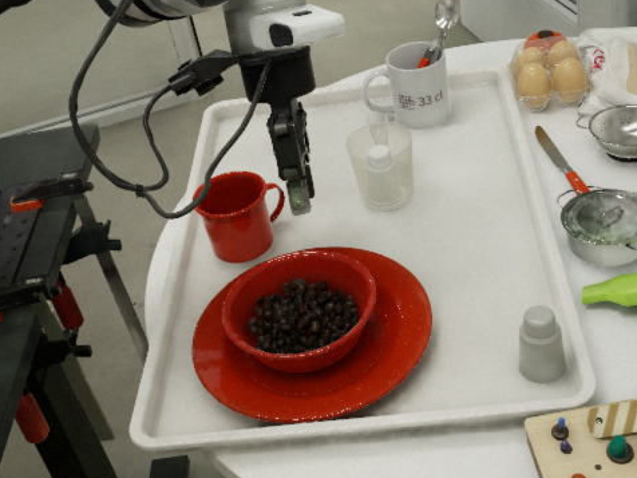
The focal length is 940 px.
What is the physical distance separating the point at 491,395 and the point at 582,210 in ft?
0.854

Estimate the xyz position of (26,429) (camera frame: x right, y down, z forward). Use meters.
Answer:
(-0.346, 0.224, 1.124)

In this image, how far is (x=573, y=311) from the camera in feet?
3.117

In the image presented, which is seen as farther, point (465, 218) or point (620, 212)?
point (465, 218)

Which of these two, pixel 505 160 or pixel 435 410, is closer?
pixel 435 410

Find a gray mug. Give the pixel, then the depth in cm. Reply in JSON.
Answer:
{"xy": [418, 91], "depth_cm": 126.4}

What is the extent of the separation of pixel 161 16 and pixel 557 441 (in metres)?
0.544

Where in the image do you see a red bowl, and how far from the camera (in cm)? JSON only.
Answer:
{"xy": [281, 267], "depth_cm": 104.9}

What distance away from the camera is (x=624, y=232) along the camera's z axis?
101.1 centimetres

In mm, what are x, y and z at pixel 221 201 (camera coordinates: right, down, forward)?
(-121, -47, 1170)

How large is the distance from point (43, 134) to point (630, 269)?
2.683ft

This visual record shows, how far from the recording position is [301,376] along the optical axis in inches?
38.50

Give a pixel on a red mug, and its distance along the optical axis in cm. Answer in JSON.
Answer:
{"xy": [229, 217], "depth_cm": 108.8}

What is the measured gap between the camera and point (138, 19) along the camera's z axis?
951 mm

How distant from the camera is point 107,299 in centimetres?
230.3

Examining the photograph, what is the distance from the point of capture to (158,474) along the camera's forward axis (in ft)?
5.902

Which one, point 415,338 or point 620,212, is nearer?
point 415,338

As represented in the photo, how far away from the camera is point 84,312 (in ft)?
7.477

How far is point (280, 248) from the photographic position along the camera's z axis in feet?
3.783

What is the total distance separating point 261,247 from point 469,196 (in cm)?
26.4
